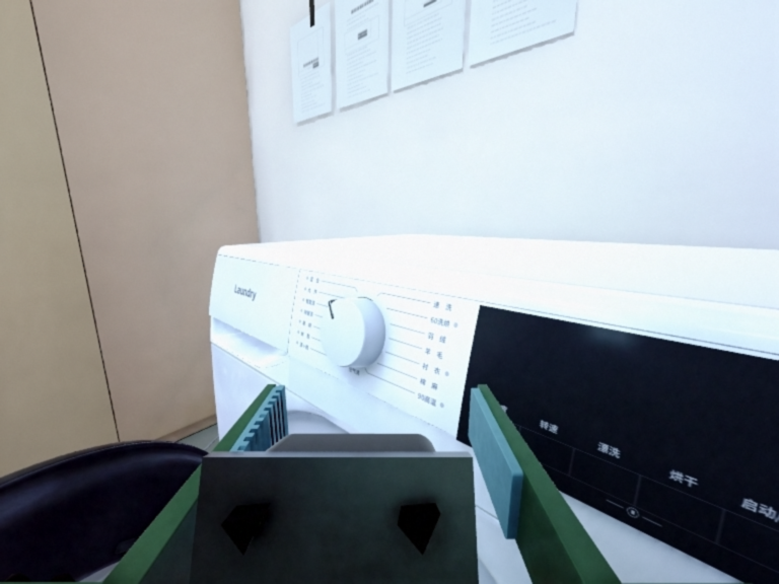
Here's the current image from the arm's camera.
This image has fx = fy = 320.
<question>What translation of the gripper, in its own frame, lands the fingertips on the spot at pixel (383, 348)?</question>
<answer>1mm right, 17mm down, 109mm forward.</answer>
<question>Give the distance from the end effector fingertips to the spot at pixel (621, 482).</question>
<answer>118mm.</answer>
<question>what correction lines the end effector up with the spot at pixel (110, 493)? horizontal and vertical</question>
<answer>227mm left, 144mm down.</answer>
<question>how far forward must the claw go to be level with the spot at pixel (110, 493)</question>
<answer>106mm.</answer>
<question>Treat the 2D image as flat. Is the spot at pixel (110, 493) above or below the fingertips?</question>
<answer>Below.</answer>
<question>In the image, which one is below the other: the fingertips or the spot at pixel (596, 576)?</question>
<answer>The spot at pixel (596, 576).</answer>
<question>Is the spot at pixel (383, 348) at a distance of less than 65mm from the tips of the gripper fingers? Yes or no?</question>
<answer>No.</answer>
